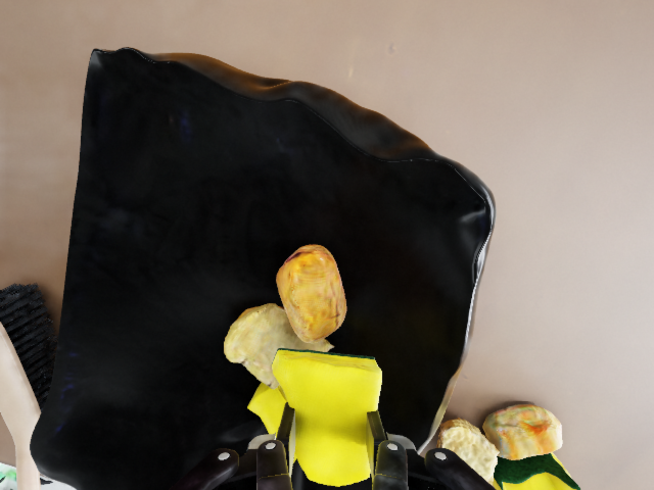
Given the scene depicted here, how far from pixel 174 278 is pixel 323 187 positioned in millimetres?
121

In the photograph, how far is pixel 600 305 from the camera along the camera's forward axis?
11.08 inches

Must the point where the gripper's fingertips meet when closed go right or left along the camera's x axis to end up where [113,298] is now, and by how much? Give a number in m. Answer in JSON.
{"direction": "left", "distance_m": 0.149}

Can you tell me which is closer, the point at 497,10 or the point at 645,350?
the point at 497,10

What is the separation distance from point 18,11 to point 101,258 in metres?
0.230

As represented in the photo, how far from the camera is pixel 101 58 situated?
0.516 feet

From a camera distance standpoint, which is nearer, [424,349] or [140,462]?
[424,349]

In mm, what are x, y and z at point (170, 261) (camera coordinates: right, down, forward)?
(-107, 11, 203)

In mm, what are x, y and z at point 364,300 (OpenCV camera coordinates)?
(29, 44, 234)

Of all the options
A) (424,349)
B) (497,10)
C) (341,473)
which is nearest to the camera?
(341,473)

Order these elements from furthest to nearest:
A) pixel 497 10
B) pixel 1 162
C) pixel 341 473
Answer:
1. pixel 1 162
2. pixel 497 10
3. pixel 341 473

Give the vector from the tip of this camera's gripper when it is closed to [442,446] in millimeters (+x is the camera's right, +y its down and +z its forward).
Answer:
(116, 104, 129)

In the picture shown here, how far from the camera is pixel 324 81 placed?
0.804 ft

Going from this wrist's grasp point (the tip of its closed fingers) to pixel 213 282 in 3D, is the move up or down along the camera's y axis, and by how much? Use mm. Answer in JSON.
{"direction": "up", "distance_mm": 74}

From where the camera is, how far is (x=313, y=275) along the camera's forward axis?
19.1 centimetres

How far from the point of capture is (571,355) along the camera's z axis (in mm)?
297

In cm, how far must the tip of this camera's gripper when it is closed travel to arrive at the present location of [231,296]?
10.6

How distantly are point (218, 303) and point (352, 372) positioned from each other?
0.379 ft

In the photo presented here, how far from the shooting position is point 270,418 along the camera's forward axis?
243mm

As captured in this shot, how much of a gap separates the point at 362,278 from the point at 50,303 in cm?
33.6

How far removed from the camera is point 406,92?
24.3 centimetres

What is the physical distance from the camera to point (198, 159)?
18.3cm

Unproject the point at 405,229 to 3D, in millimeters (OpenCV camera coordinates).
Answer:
(50, -10, 192)

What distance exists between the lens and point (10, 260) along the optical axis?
1.001 feet

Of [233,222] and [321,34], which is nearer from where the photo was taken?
[233,222]

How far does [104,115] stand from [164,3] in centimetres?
13.9

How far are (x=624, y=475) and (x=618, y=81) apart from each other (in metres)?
0.411
